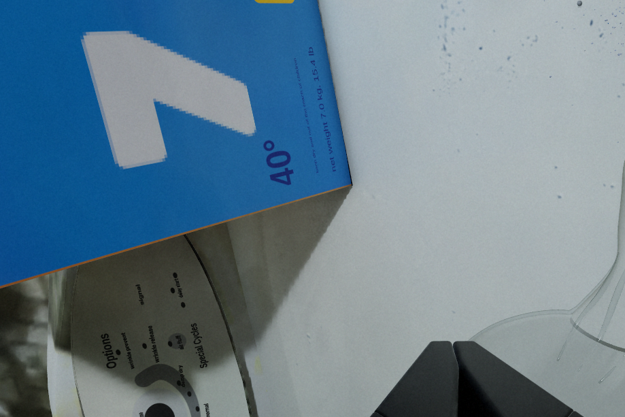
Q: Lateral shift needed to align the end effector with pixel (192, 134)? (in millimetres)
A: That's 118 mm left.
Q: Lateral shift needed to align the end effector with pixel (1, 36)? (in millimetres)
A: That's 174 mm left.
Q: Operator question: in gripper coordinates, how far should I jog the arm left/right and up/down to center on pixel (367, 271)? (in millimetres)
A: It's 32 mm left and 78 mm down.
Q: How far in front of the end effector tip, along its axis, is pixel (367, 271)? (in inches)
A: Looks like 10.5 in.
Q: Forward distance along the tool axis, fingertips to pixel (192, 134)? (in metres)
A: I'd say 0.199 m.
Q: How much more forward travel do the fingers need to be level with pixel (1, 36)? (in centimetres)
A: 15.0 cm from the fingertips.
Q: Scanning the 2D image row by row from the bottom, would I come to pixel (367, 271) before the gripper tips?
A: No.
